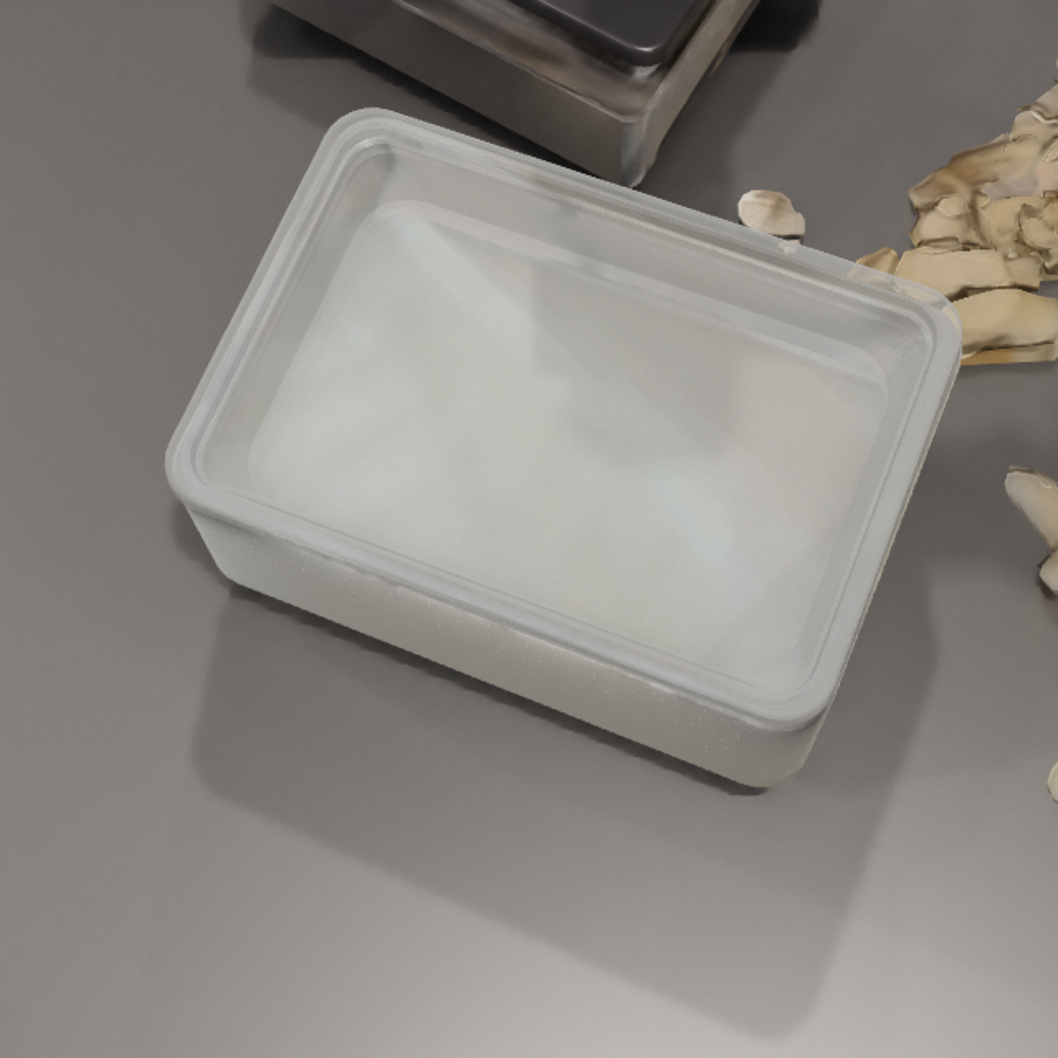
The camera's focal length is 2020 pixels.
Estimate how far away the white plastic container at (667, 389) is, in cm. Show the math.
True size ≈ 23.6 cm
Edge pixels: (250, 282), (895, 523)
Apparent size = √((895 - 250)² + (523 - 282)²) = 689 px
Depth = focal length × true size / apparent size = 2020 × 23.6 / 689 = 69.2 cm
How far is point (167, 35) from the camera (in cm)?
87.3
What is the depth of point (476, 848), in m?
0.757
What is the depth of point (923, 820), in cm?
76.0
